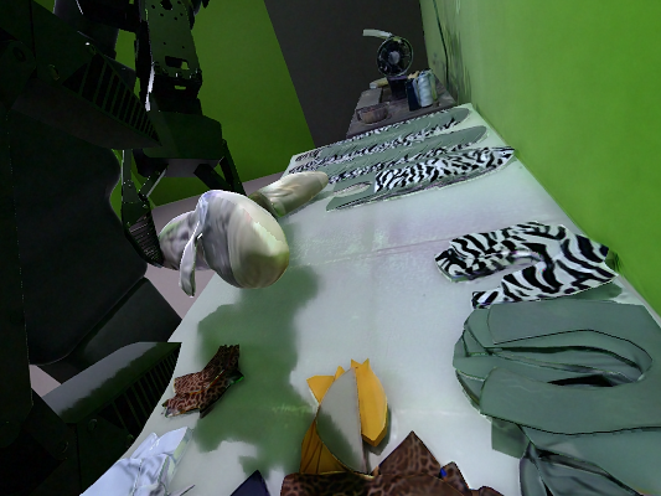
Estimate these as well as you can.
1. For my depth test, please say which of the grey half-round panel at (334, 427) and the off-white shoe at (246, 241) is the farther object. Reply in plain English.
The grey half-round panel.
2. Need depth of point (241, 233) from the camera. Report lengths in mm. Reply in plain English.
Roughly 188 mm.
3. So how far away from us is point (581, 261) in this picture (mm)? Reply in plain English.
Looks like 366 mm.
4. What distance separates the off-white shoe at (246, 241) from point (83, 19) (mm)? Reply in plain English.
My estimate is 543 mm.
5. Checking: how far is point (83, 19) from my camera right now (mm)? Reply in plain English.
Approximately 447 mm.
6. How far away does point (98, 137) sit from the point where this was shot (mm)? Reply in plain English.
It's about 127 mm away.
7. From this vantage point, how far off is point (657, 455) (mm)? Reply in plain English.
Maybe 201 mm.
8. Estimate the distance from the camera to point (174, 391). Report lengths in mm. Reply in plain English.
Around 405 mm.
